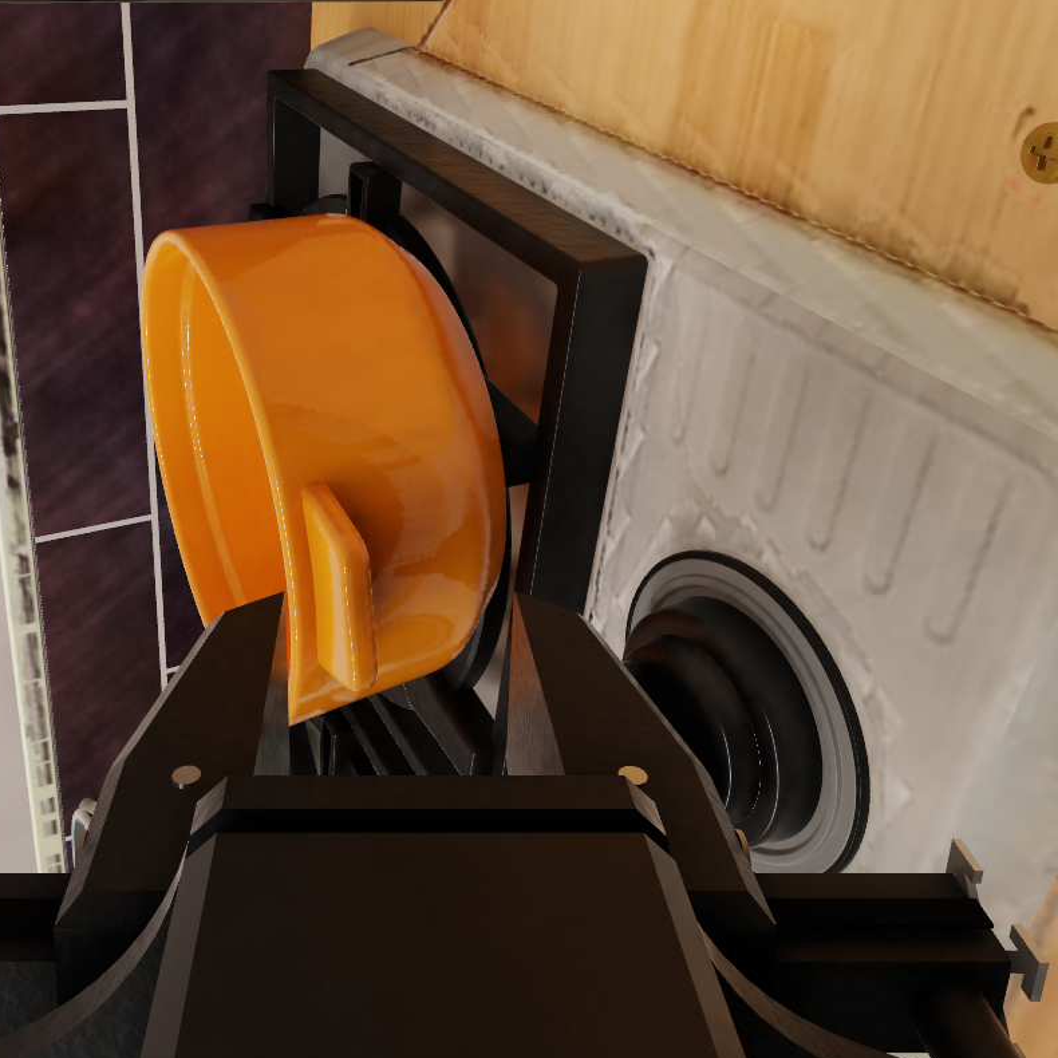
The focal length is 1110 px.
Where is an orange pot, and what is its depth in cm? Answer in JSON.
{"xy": [268, 443], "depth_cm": 16.0}
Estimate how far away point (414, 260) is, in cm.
19.2
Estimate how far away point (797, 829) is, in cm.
15.7
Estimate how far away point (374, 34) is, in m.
0.278
